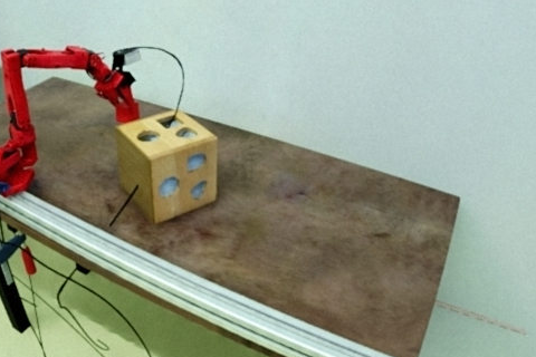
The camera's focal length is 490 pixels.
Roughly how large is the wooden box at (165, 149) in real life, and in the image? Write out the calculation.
True size ~ 19.3 cm
Edge pixels: (155, 114), (183, 213)
Size in pixels = sqrt((183 - 155)**2 + (213 - 114)**2) = 103 px
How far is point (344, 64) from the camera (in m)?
1.008
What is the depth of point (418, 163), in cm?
103.4
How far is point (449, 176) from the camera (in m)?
1.011
